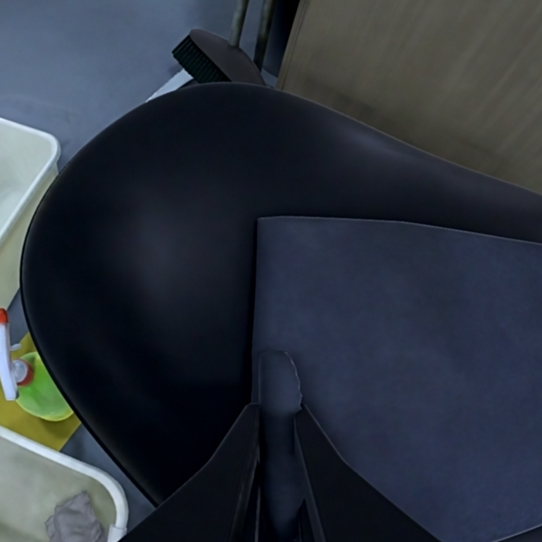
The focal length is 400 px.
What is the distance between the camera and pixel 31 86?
71.5cm

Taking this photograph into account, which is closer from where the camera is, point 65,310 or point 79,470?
point 65,310

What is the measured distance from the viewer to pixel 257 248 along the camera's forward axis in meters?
0.13

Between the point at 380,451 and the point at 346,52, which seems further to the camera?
the point at 346,52

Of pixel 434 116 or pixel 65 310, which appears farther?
pixel 434 116

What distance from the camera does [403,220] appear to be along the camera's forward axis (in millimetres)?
154

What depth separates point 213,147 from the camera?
6.00 inches

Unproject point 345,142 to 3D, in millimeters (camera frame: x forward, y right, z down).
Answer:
(169, 33, -58)

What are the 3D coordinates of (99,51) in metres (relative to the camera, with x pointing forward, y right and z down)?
(0.791, -0.412, -0.519)

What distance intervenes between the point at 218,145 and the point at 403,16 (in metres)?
0.24

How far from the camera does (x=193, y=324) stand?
0.12 m

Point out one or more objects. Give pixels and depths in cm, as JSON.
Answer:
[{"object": "broom", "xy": [214, 66], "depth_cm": 64.6}]

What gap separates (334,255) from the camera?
4.86 inches

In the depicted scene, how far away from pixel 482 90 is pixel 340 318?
10.99 inches

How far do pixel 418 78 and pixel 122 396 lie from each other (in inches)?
13.15

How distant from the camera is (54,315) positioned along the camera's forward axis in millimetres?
124

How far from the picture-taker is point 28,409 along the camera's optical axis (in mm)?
408

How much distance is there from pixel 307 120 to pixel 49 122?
28.65 inches
